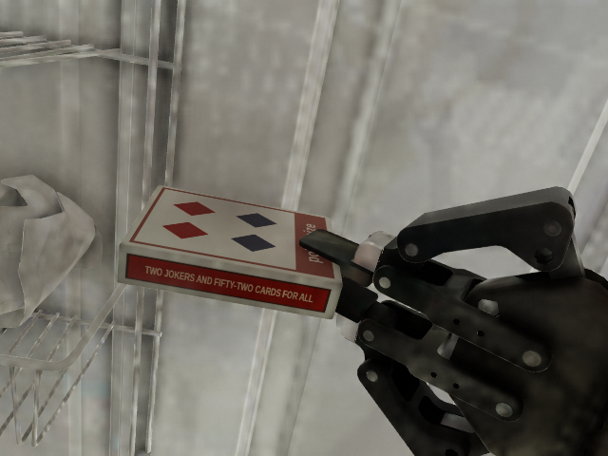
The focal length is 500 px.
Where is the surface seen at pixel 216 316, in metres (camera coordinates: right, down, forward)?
(-0.065, 0.066, 0.363)

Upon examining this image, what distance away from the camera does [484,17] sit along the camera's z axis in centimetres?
28.2

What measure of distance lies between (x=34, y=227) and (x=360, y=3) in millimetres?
226

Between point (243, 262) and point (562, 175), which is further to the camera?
point (562, 175)

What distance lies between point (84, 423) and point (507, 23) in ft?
1.431

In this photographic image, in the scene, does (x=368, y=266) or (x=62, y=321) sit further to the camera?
(x=62, y=321)

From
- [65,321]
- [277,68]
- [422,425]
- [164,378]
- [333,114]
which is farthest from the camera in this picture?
[164,378]

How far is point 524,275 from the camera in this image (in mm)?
192

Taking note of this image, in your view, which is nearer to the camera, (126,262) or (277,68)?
(126,262)

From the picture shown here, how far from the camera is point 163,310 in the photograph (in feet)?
1.181

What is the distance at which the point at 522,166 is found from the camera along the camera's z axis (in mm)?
320

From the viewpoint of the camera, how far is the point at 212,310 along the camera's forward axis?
360 millimetres

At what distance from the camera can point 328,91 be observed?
0.995 ft

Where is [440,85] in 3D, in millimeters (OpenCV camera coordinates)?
(80, -84, 297)

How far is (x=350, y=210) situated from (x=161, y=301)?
149 mm

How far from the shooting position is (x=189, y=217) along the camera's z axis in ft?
0.731

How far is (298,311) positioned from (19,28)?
0.232 m

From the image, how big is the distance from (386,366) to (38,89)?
0.837 feet

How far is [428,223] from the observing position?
0.187 metres

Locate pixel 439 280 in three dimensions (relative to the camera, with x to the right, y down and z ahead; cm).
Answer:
(5.8, 2.2, 21.4)

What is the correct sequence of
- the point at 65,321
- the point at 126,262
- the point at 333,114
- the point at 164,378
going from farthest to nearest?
the point at 164,378 → the point at 65,321 → the point at 333,114 → the point at 126,262

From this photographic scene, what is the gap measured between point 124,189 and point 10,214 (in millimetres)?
68

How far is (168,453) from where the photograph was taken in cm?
42.4
